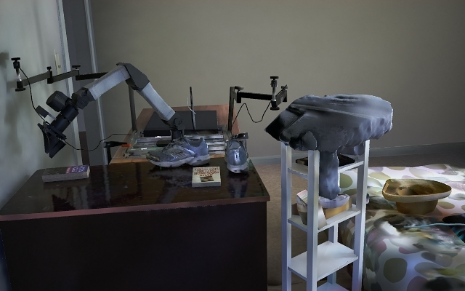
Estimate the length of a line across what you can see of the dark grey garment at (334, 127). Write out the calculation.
Real size ≈ 32.7 cm
Edge pixels: (304, 96), (360, 155)
Size in the image = sqrt((360 - 304)^2 + (155 - 96)^2) = 81 px
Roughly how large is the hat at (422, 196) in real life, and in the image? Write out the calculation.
Real size ≈ 31.8 cm
Edge pixels: (383, 196), (447, 196)
Size in the image = 447 - 383 = 64 px
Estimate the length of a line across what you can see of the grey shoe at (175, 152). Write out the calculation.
Real size ≈ 25.8 cm
Edge pixels: (146, 154), (208, 150)
Size in the image = sqrt((208 - 146)^2 + (154 - 150)^2) = 62 px
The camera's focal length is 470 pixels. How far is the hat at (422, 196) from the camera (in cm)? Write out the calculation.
Depth = focal length * real size / size in the image = 470 * 31.8 / 64 = 233.5 cm
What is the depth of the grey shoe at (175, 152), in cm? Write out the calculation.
Depth = focal length * real size / size in the image = 470 * 25.8 / 62 = 195.6 cm
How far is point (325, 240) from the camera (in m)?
2.88
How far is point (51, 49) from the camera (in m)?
2.48
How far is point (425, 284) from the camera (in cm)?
177.7
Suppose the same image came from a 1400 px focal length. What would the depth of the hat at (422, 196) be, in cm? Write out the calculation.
Depth = focal length * real size / size in the image = 1400 * 31.8 / 64 = 695.6 cm
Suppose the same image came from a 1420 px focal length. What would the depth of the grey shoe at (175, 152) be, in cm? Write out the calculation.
Depth = focal length * real size / size in the image = 1420 * 25.8 / 62 = 590.9 cm
